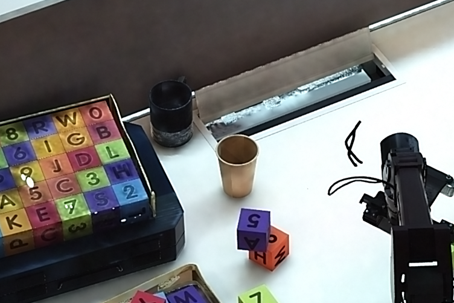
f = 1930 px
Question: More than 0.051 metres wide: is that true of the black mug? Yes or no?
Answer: Yes.

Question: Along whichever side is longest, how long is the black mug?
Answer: 0.12 metres.

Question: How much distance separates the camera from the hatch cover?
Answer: 3.54 metres.

